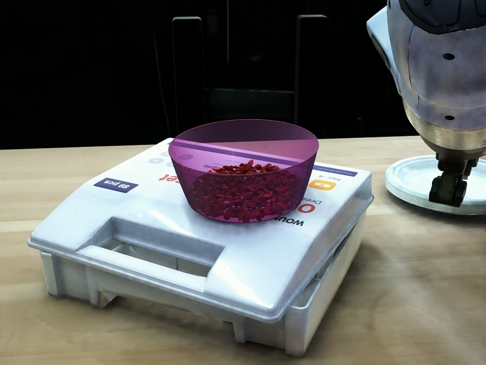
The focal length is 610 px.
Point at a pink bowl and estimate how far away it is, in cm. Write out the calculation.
Pixel: (248, 191)
Opposite edges: (175, 171), (311, 171)
Size in pixels = 311 − 175 = 136 px
Real size ≈ 10.3 cm
Depth = focal length × real size / size in pixels = 610 × 10.3 / 136 = 46.2 cm
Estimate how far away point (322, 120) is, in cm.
131.9
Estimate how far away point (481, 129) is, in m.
0.398
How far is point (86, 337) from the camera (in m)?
0.450
